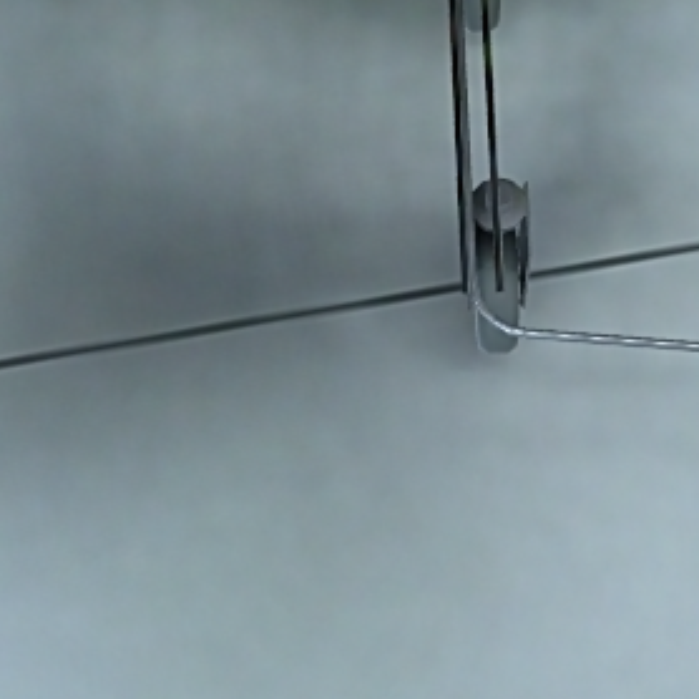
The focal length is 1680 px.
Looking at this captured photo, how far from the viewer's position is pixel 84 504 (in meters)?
1.077

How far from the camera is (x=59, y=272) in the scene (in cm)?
113.3

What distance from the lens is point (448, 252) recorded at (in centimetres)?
112.4

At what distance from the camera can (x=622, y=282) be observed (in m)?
1.110

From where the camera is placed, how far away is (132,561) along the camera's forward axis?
1.063m

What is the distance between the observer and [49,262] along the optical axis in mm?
1136

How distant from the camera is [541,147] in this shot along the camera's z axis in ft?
3.763

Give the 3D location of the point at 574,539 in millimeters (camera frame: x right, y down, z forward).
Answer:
(142, 120, 1053)

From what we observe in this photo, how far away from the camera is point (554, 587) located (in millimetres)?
1043

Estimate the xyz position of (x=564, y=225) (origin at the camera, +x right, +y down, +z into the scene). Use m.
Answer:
(0.144, -0.083, 1.127)

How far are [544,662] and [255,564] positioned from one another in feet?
0.628

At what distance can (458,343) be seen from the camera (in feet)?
3.615

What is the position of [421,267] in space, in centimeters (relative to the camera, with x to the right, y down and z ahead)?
(4.8, -5.4, 112.1)
